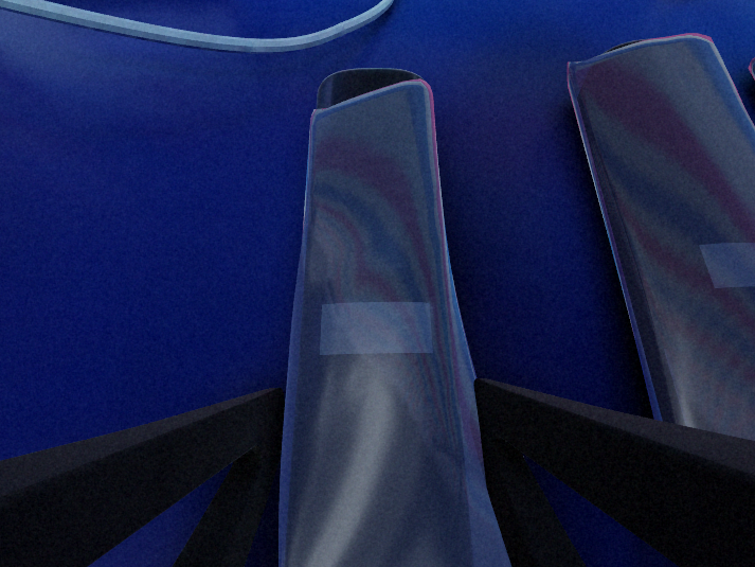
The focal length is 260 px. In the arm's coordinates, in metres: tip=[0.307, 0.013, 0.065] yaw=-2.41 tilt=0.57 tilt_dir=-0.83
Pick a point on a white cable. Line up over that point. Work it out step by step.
White cable: pixel (40, 7)
Where the gripper would land: (378, 405)
Gap right in the image ≈ -0.088 m
Gap up in the image ≈ 0.101 m
Image right, in the arm's axes = (cos(yaw), sin(yaw)) = (cos(-2.41), sin(-2.41)) = (-0.744, -0.668)
Image up, in the arm's axes = (-sin(yaw), cos(yaw)) = (0.668, -0.744)
Move = gap right × image right + gap up × image up = -0.088 × (-0.744, -0.668) + 0.101 × (0.668, -0.744) = (0.133, -0.016) m
Target = tip + move = (0.307, 0.013) + (0.133, -0.016) = (0.440, -0.003) m
Distance to move = √(0.133² + (-0.016)²) = 0.134 m
Lined up before the move (within 0.02 m)? 0.134 ≥ 0.02, so no
